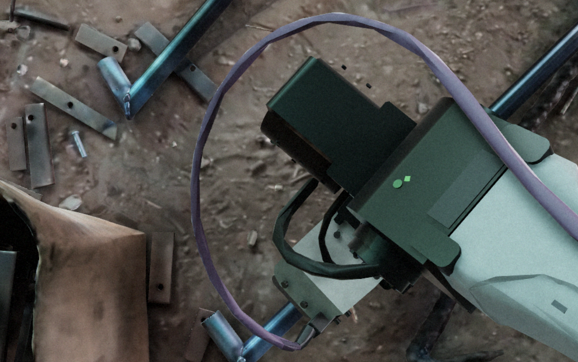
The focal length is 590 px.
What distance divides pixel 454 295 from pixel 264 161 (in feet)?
1.030

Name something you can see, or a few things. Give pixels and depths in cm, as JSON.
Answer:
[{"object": "loose drilled plate", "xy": [91, 35], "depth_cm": 55.6}, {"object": "scattered small drilled plates", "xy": [38, 158], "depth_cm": 55.1}, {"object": "dark pipe", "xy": [194, 26], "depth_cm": 53.0}, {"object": "rough rod", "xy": [421, 340], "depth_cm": 50.0}, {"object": "metal plate", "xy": [162, 273], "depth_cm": 53.8}]

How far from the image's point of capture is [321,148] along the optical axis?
310 mm

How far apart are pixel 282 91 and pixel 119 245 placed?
0.834 ft

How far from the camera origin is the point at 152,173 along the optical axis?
548 mm

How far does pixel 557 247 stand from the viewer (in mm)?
203

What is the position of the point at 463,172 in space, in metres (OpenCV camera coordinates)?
(0.069, -0.003, 0.236)

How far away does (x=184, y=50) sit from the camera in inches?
21.00

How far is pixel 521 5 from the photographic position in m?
0.534

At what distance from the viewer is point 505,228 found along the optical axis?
0.710 feet

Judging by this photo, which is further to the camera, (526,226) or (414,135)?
(414,135)

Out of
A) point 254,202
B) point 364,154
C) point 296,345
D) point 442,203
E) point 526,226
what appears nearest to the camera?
point 526,226

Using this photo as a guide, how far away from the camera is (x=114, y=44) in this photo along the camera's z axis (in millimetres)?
554

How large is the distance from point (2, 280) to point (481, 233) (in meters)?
0.357

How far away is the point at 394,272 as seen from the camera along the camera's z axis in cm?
25.6

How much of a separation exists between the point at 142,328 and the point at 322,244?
0.233 m

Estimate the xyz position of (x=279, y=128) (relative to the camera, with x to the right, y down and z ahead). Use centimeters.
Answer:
(-0.5, -3.0, 33.8)

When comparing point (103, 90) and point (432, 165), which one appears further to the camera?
point (103, 90)
